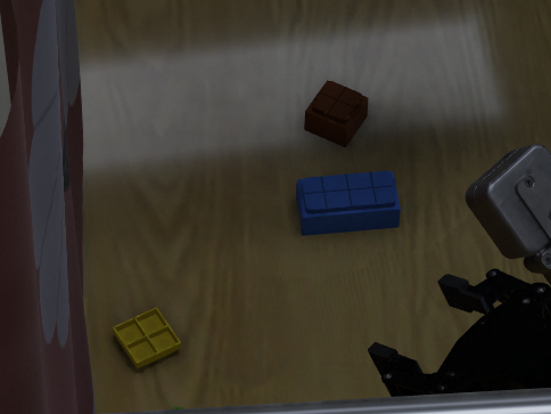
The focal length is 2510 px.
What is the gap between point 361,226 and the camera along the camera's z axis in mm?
1625

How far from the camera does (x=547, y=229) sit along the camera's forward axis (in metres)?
1.198

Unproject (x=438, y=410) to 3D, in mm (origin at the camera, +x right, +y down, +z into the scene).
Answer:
(32, 39, 489)

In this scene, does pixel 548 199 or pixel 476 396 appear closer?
pixel 476 396

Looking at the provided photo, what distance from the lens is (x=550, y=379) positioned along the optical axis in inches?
50.35

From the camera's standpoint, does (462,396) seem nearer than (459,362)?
Yes

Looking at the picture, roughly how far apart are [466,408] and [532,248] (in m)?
0.713

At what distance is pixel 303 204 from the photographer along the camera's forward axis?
161.7cm

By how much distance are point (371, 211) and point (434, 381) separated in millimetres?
311

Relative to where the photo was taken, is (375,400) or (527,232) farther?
(527,232)

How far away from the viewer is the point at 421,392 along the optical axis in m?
1.323

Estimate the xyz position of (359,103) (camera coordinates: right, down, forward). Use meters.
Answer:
(0.055, -0.069, 1.667)

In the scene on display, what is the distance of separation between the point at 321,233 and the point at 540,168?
1.426 feet

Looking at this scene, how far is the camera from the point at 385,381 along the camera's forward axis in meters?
1.341

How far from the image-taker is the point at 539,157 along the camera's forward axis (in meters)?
1.204

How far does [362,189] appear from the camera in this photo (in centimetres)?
161.9

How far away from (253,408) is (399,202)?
1.134m
